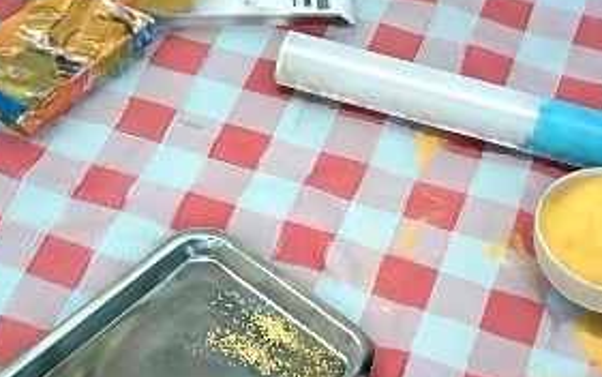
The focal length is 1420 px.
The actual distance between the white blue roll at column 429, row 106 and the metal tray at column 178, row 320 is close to 10.6 inches.
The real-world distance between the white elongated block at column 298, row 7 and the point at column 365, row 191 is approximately 7.7 inches.
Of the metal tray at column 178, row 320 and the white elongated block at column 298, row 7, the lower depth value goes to the metal tray.
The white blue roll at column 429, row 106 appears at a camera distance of 43.8 inches.
